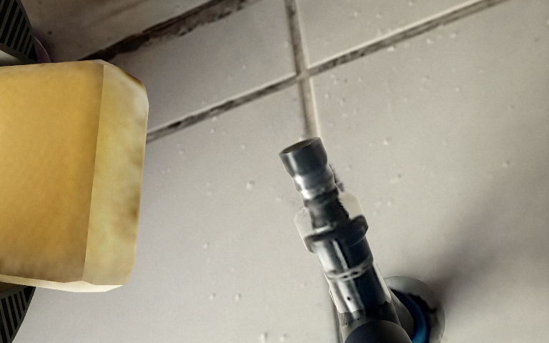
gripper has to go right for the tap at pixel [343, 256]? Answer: Yep
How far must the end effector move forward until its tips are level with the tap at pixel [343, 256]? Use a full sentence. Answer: The along-axis distance from the fingertips to the tap at pixel [343, 256] works out to 4.4 cm.
